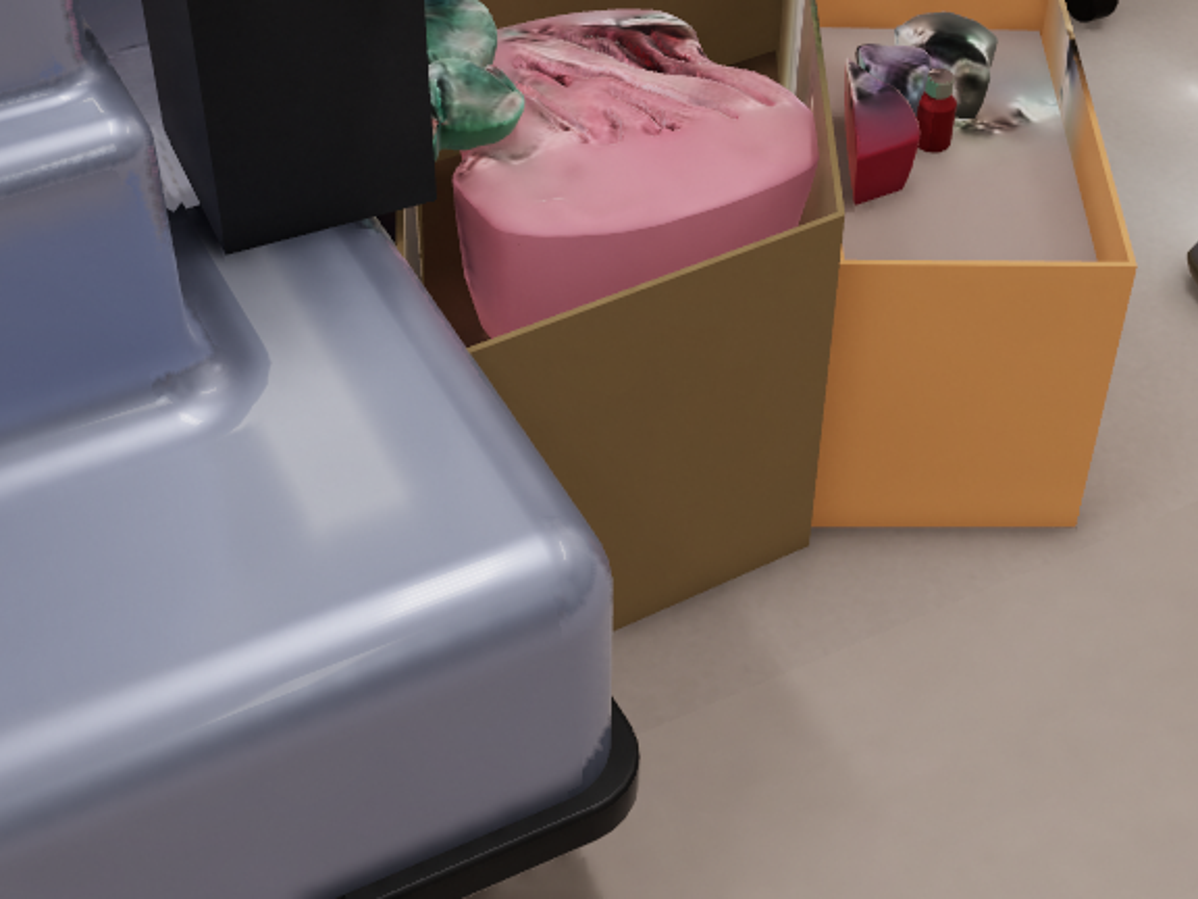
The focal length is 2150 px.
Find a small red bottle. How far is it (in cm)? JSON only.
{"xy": [939, 100], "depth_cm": 164.5}
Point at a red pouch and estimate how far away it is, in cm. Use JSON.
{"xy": [876, 125], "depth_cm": 159.3}
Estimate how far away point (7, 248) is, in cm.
112.5
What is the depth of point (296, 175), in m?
1.330
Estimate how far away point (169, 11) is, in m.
1.277
